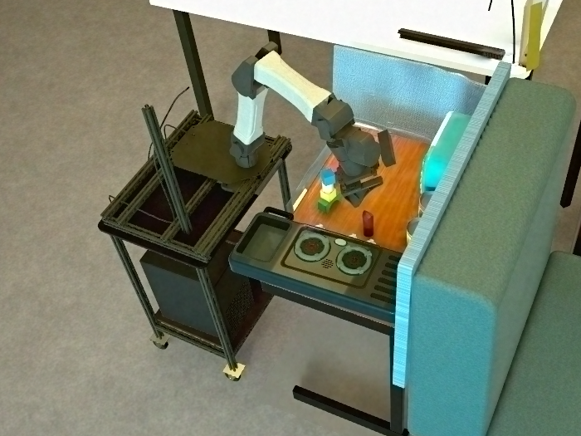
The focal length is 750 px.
deeper of the surface at column 405, row 61 and the surface at column 309, row 110: the surface at column 405, row 61
the toy stove at column 265, row 253 camera distance: 6 ft
distance from the surface at column 510, row 217 to the surface at column 405, row 61: 3 ft
the surface at column 248, row 83 vs the surface at column 510, row 217 nearer camera: the surface at column 510, row 217
